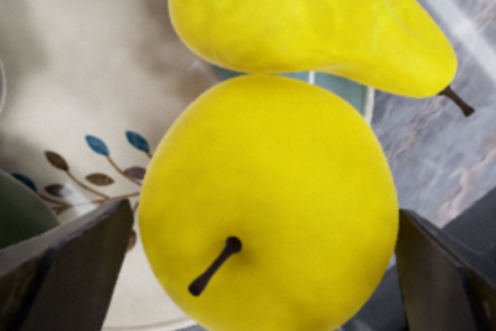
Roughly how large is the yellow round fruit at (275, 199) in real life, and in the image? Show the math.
Actual size ~ 7.0 cm
Edges: (210, 330), (330, 91)
Size in pixels = sqrt((330 - 210)**2 + (330 - 91)**2) = 267 px
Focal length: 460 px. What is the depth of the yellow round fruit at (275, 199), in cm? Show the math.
Distance from the camera = focal length * actual size / size in pixels = 460 * 7.0 / 267 = 12.1 cm
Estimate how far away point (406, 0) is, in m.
0.135
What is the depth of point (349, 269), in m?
0.112
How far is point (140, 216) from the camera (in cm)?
12.6
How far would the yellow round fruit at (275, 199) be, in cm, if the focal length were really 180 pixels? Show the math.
Distance from the camera = focal length * actual size / size in pixels = 180 * 7.0 / 267 = 4.7 cm
